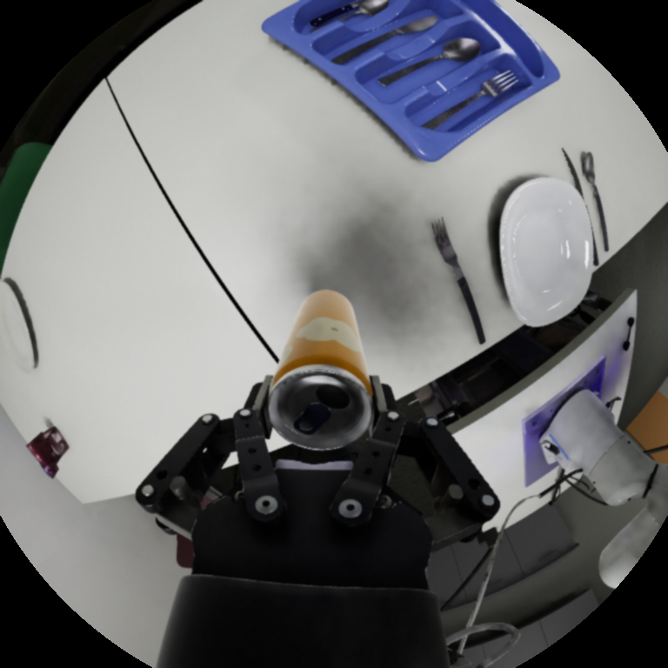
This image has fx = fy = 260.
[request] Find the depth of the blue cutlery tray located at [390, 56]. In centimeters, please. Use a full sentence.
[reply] From the lens, the blue cutlery tray located at [390, 56] is about 18.3 cm away.
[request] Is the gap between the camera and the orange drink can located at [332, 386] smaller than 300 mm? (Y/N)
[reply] Y.
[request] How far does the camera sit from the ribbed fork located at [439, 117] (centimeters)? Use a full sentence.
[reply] The camera is separated from the ribbed fork located at [439, 117] by 22.7 cm.
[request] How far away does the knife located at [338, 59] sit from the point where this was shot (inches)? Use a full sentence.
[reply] The estimated depth of the knife located at [338, 59] from the camera is 7.6 in.
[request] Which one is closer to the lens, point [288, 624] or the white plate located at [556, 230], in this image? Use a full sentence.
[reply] Checking point [288, 624] against the white plate located at [556, 230], the one with less depth is point [288, 624].
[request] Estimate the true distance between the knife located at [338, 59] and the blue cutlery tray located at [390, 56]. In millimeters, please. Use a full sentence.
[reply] The blue cutlery tray located at [390, 56] lies at a distance from the knife located at [338, 59] of about 64 mm.
